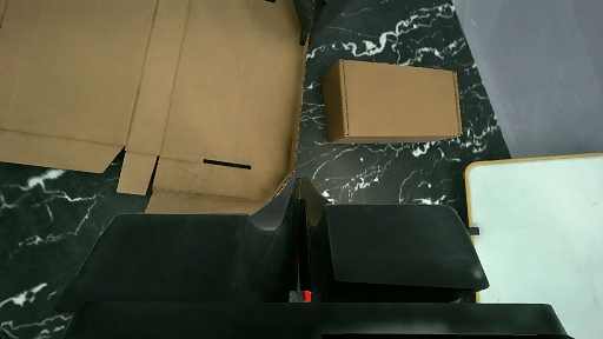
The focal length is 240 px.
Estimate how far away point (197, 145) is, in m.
0.243
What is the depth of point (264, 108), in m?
0.260
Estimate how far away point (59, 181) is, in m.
0.237
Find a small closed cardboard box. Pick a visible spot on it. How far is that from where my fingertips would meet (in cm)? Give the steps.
Where the fingertips would meet: at (301, 173), depth ≈ 14.5 cm
Small closed cardboard box: at (422, 104), depth ≈ 31.5 cm
Ahead = object depth − fingertip depth = 31.5 − 14.5 = 17.0 cm
Right of the fingertips ≈ 16.0 cm
Down from the fingertips ≈ -8.8 cm
Distance = √(ahead² + right² + down²) = √(17.0² + 16.0² + (-8.8)²) = 24.9 cm
